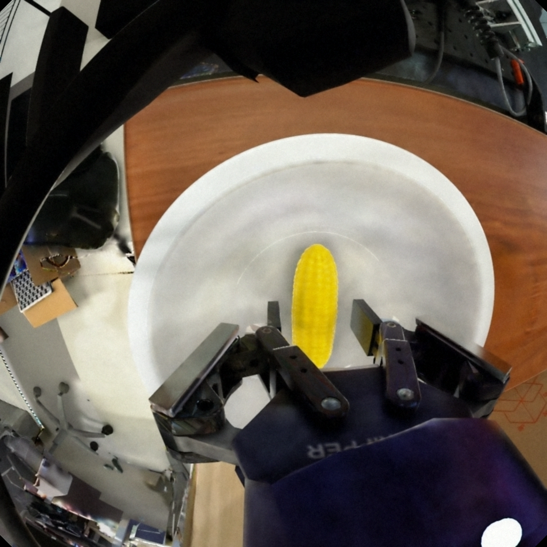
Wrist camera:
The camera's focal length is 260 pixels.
Quick check: how far is the spot at pixel 270,218 from the yellow toy corn at 321,327? (Unit: m) Answer: 0.074 m
Compute the depth of the office chair at 51,467 in camera coordinates. (Unit: m) Answer: 0.736 m
Is distance camera to the yellow toy corn at 321,327 smaller than 0.3 m? Yes or no? Answer: yes
Could you check if the spot at pixel 270,218 is closer to the camera than 0.28 m? Yes or no? Answer: yes
What depth would a depth sensor at the camera report for the spot at pixel 137,445? (Unit: m) Answer: 1.306 m
Between the spot at pixel 165,238 and the spot at pixel 412,151, which is at greater depth? Answer: the spot at pixel 412,151
The spot at pixel 419,187 is it farther from camera than the spot at pixel 409,310? Yes or no? Answer: no
Is the spot at pixel 167,332 less than 0.07 m out from the lens? Yes or no? Answer: no
